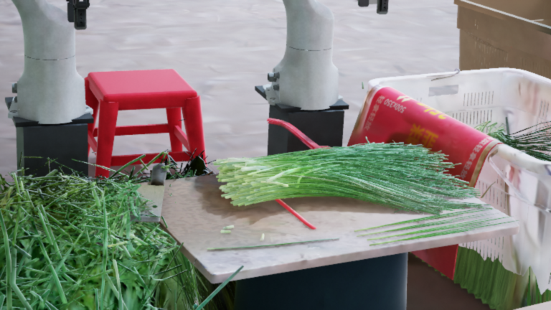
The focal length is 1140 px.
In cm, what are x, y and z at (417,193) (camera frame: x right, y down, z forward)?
(26.6, 7.2, 213.6)

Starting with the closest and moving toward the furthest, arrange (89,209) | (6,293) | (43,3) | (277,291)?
(6,293), (89,209), (277,291), (43,3)

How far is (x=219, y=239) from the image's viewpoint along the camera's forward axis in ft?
6.31

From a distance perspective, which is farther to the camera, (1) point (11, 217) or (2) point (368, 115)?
(2) point (368, 115)

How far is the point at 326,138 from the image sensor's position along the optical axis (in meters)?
2.71

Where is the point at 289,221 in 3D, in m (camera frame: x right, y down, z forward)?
(0.025, 0.117, 2.014)

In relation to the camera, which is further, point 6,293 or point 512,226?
point 512,226

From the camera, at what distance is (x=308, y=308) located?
2.06m

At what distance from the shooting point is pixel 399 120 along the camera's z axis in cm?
254.9

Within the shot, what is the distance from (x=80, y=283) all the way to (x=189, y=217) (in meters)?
0.26

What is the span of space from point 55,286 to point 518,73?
59.52 inches

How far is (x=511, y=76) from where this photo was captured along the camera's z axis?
2923 mm

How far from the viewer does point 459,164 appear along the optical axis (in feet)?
7.69

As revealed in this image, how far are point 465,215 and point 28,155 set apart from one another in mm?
981

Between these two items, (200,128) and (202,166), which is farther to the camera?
(200,128)

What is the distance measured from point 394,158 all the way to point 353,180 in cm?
20.1

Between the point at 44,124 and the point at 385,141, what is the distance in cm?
75.7

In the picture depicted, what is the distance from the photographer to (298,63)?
8.724 feet

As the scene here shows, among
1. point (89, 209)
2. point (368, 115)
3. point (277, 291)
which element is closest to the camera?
point (89, 209)

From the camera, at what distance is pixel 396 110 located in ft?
8.43

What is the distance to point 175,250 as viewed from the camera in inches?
78.72

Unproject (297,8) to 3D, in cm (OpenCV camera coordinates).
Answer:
(5.0, -33.5, 261.6)

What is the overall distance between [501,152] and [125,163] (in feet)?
3.58
